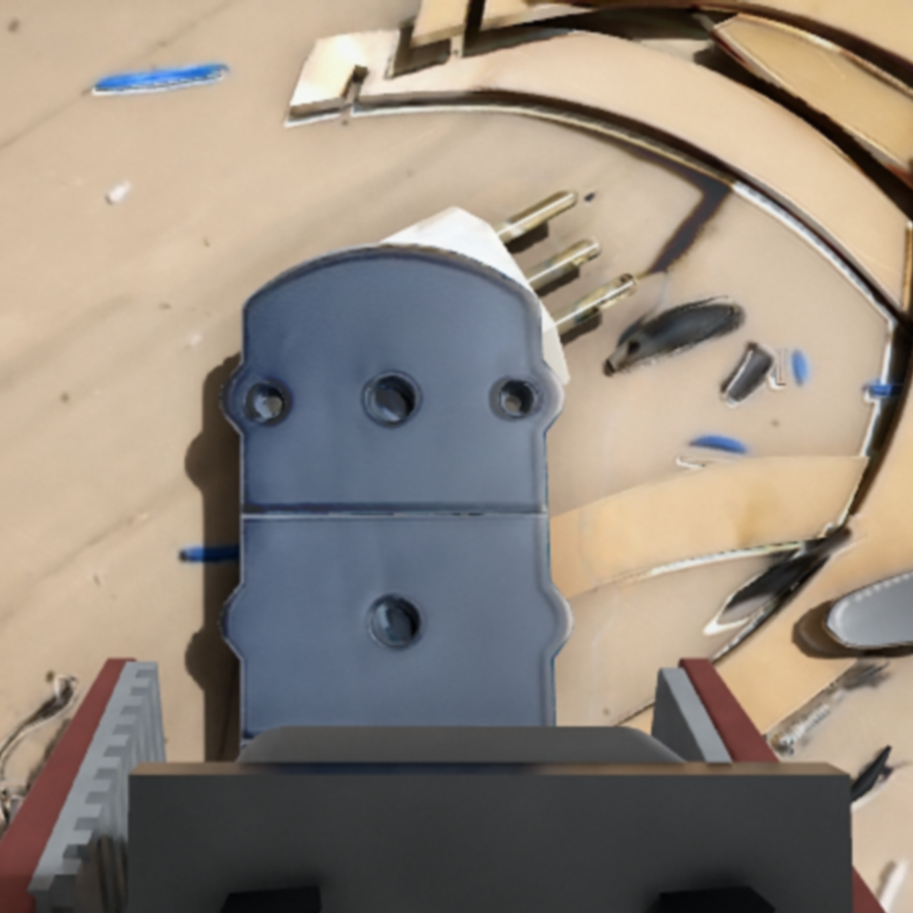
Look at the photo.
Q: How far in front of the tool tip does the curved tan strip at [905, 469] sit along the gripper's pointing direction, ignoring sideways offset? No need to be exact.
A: 2 in
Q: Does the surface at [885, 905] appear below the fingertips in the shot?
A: yes
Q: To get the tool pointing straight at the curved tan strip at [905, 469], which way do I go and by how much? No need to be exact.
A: right: 4 in; up: 1 in
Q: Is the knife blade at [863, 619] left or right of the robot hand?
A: right
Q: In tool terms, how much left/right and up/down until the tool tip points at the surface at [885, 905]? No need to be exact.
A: right: 3 in; down: 2 in
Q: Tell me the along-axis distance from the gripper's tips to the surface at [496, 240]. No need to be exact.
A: 2 in
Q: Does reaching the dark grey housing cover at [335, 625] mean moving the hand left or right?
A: left
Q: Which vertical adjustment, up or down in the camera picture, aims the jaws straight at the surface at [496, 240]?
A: up
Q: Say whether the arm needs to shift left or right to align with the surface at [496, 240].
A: right
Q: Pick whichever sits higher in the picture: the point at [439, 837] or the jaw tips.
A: the jaw tips
